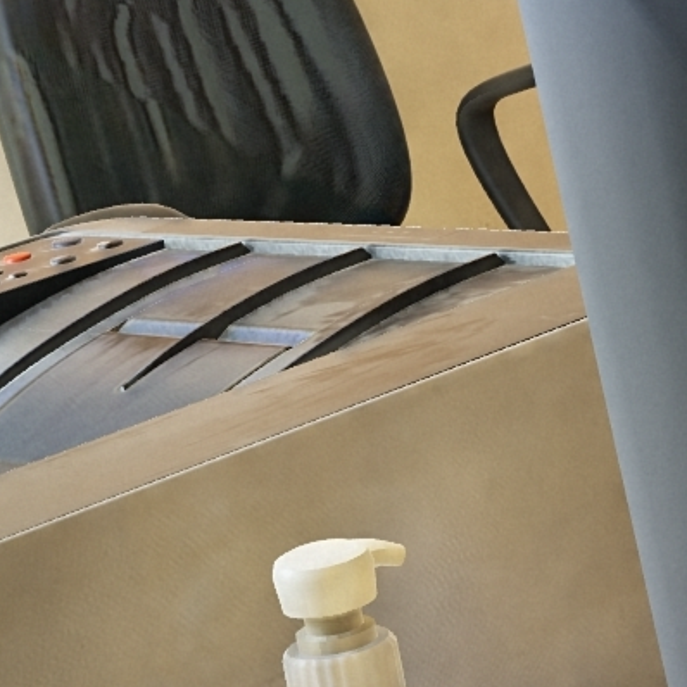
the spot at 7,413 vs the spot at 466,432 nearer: The spot at 466,432
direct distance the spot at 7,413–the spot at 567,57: 50 cm
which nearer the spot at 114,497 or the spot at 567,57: The spot at 567,57
